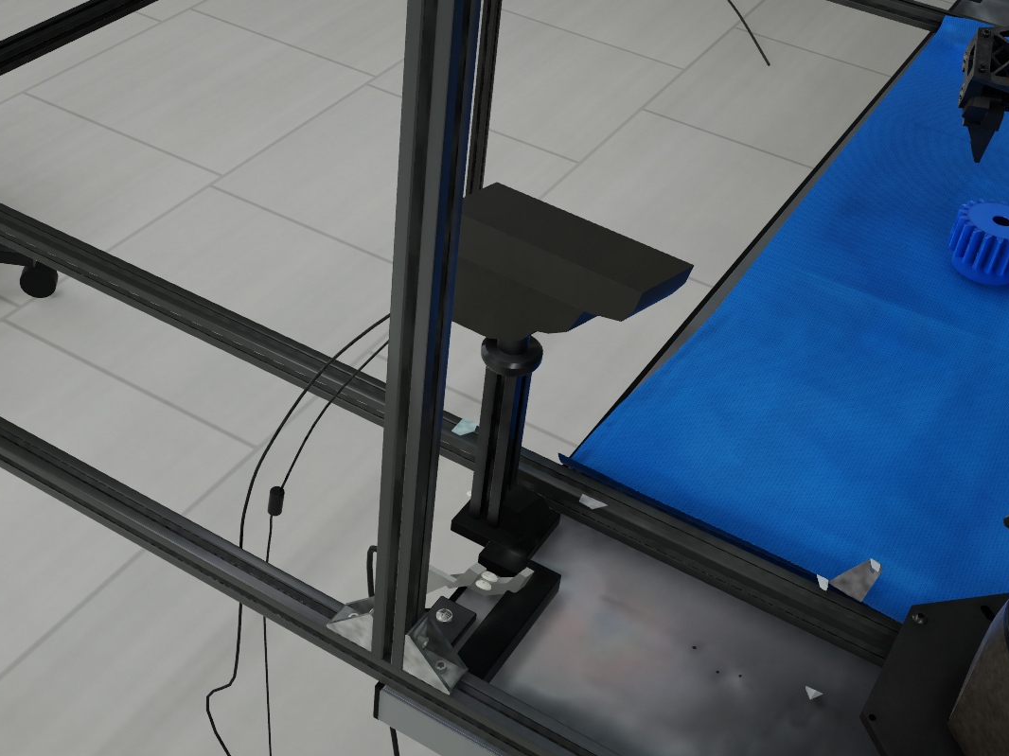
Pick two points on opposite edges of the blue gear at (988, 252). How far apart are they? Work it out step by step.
Actual size ≈ 6.6 cm
Opposite edges: (976, 281), (1008, 206)
Size in the image = √((1008 − 976)² + (281 − 206)²) = 82 px
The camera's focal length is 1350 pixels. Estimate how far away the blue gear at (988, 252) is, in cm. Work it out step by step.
Distance = focal length × actual size / size in the image = 1350 × 6.6 / 82 = 108.7 cm
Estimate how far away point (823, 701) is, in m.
0.737
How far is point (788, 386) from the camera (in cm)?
94.4
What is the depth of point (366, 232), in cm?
236.1
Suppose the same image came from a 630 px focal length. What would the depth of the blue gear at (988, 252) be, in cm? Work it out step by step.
Distance = focal length × actual size / size in the image = 630 × 6.6 / 82 = 50.7 cm
